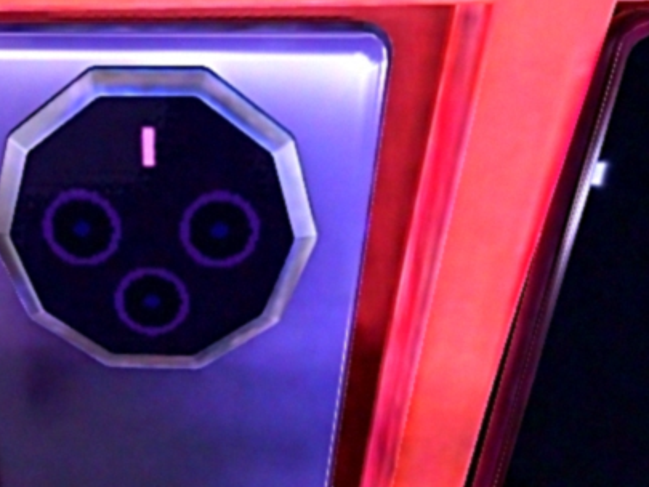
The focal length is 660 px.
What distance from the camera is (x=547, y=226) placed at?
0.13 m

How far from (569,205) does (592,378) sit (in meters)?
0.03

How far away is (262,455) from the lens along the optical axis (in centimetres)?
13.5

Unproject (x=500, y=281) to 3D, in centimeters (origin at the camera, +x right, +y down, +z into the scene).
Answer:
(2.7, 0.7, 11.9)

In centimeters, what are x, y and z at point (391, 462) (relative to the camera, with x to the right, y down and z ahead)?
(1.2, 4.3, 13.2)

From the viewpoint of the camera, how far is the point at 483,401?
5.03 inches

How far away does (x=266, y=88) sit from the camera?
0.356 ft

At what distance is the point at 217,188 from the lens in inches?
4.35

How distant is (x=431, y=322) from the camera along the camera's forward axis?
120 mm

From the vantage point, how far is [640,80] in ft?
0.39

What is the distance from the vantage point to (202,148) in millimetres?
108

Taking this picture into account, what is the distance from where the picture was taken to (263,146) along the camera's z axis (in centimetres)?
10.9

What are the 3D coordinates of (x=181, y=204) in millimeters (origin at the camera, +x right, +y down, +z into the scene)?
(-25, -7, 110)

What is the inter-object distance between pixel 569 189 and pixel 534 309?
0.86 inches
